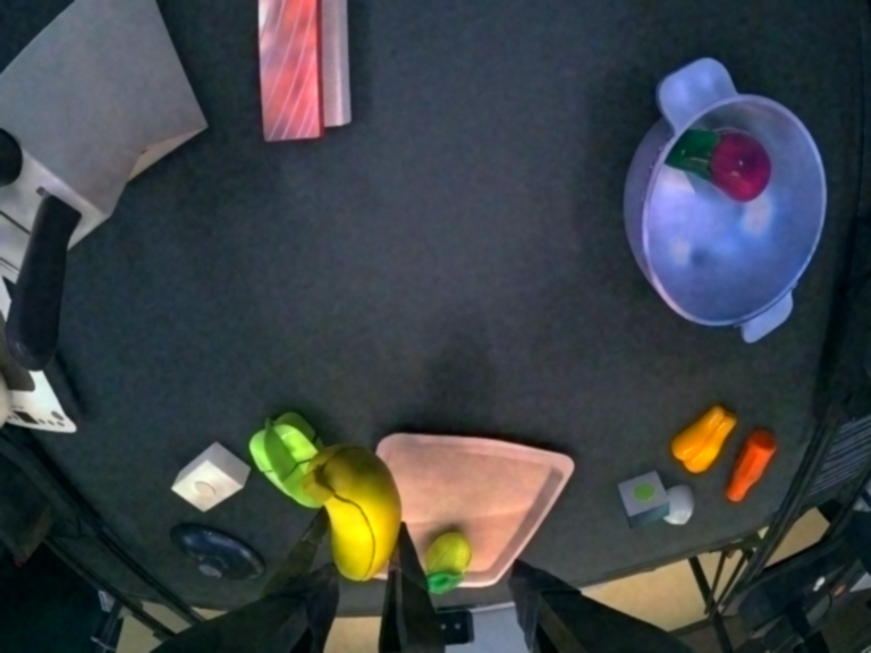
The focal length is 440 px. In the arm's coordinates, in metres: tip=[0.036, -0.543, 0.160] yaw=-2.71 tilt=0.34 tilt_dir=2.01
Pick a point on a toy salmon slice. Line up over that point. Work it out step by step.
Toy salmon slice: pixel (284, 24)
Going straight down, the gripper lands at: (428, 331)
Gap right in the image ≈ -0.058 m
Gap up in the image ≈ 0.170 m
Image right, in the arm's axes = (cos(yaw), sin(yaw)) = (cos(-2.71), sin(-2.71)) = (-0.908, -0.418)
Image up, in the arm's axes = (-sin(yaw), cos(yaw)) = (0.418, -0.908)
Move = gap right · image right + gap up · image up = -0.058 · (-0.908, -0.418) + 0.170 · (0.418, -0.908) = (0.124, -0.130) m
New position = tip + move = (0.036, -0.543) + (0.124, -0.130) = (0.160, -0.673) m
Length of the move = √(0.124² + (-0.130)²) = 0.180 m
Lined up before the move (within 0.02 m)? 0.180 ≥ 0.02, so no
